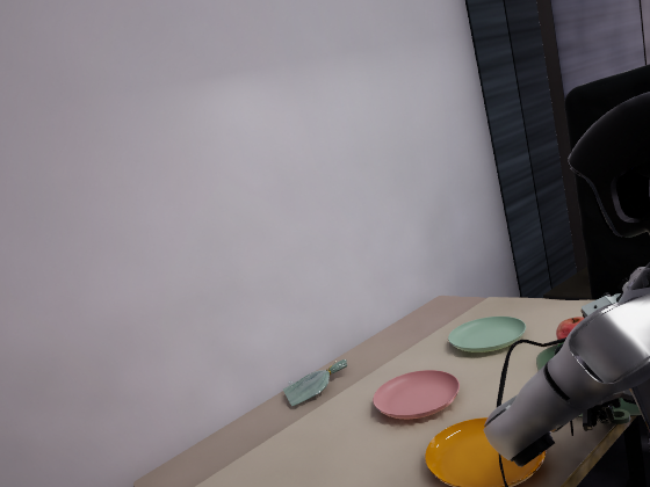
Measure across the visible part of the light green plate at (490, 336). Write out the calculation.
Actual size ≈ 18.7 cm
Opposite edges: (449, 340), (525, 328)
Size in pixels = sqrt((525 - 449)^2 + (340 - 328)^2) = 77 px
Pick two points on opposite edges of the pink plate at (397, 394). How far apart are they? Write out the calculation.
Actual size ≈ 18.8 cm
Opposite edges: (373, 403), (459, 386)
Size in pixels = sqrt((459 - 373)^2 + (403 - 386)^2) = 88 px
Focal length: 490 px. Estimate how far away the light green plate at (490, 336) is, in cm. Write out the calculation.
Depth = focal length * actual size / size in pixels = 490 * 18.7 / 77 = 119.0 cm
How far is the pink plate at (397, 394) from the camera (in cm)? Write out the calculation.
Depth = focal length * actual size / size in pixels = 490 * 18.8 / 88 = 104.7 cm
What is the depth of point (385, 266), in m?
1.546
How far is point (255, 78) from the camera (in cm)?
124.3
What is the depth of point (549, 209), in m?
2.055
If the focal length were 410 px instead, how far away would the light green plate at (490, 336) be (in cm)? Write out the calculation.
Depth = focal length * actual size / size in pixels = 410 * 18.7 / 77 = 99.6 cm
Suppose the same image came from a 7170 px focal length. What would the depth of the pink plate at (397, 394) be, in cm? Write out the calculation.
Depth = focal length * actual size / size in pixels = 7170 * 18.8 / 88 = 1531.8 cm
